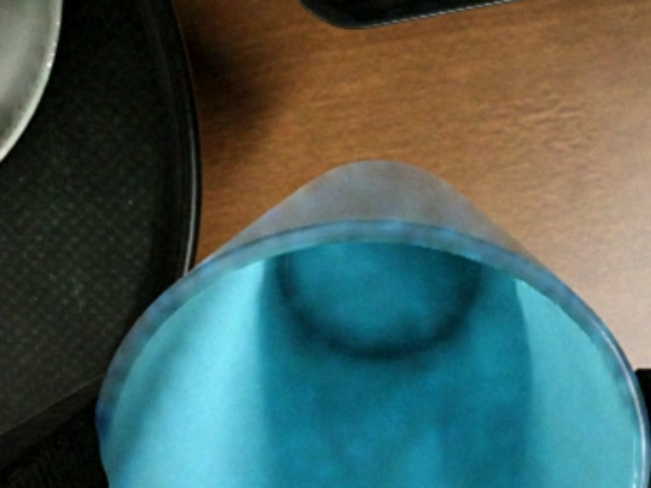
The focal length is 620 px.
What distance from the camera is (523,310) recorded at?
0.12 m

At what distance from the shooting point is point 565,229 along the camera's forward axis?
243mm

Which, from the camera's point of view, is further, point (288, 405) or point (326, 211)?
point (288, 405)

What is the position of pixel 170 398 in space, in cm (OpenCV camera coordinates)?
(-2.5, 2.6, 10.5)

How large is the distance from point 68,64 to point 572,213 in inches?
7.67

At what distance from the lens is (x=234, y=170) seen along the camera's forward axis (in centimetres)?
24.1

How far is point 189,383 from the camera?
112 millimetres

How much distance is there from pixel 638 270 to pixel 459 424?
0.15 meters

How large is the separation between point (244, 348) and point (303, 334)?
0.096ft

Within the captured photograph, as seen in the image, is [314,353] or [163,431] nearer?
[163,431]

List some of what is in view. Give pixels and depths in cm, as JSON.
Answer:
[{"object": "blue cup", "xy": [276, 455], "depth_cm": 12.8}]

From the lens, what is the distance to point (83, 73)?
0.748 ft

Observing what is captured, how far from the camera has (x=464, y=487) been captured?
0.12 meters

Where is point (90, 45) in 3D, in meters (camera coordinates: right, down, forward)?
(-0.081, -0.068, 0.225)

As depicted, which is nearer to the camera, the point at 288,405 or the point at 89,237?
the point at 288,405

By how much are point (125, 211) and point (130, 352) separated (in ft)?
0.56

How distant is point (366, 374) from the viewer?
0.16 m

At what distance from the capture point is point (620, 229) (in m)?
0.24
